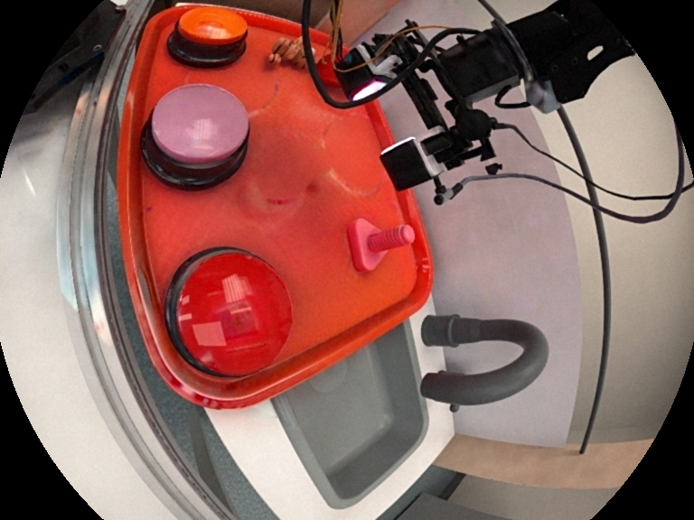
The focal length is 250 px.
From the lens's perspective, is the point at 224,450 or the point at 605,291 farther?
the point at 224,450

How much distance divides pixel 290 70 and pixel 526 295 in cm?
37.5

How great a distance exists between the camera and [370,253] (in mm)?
227

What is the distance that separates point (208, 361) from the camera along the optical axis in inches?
4.31

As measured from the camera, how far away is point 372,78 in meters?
0.124

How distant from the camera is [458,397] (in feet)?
0.480

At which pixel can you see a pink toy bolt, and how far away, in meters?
(367, 237), 0.228 meters

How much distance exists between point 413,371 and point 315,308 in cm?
16.0

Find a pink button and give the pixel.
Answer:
[197, 124]

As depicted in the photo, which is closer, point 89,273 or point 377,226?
point 89,273

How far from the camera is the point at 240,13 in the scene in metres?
0.169

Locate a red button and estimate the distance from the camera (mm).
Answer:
[208, 308], 111 mm

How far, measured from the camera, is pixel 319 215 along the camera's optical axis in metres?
0.216

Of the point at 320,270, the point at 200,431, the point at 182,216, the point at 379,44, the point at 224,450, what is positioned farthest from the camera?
the point at 224,450

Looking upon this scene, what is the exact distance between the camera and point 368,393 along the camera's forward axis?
298 mm

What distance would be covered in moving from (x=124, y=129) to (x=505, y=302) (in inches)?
15.64

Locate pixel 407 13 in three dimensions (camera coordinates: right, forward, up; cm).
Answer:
(9.0, 22.7, 36.9)

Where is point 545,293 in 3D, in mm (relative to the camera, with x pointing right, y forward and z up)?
(219, 207, -37)

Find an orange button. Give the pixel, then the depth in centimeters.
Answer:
(198, 44), 12.7 centimeters

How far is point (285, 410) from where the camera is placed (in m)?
0.165

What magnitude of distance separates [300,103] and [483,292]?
0.304 meters
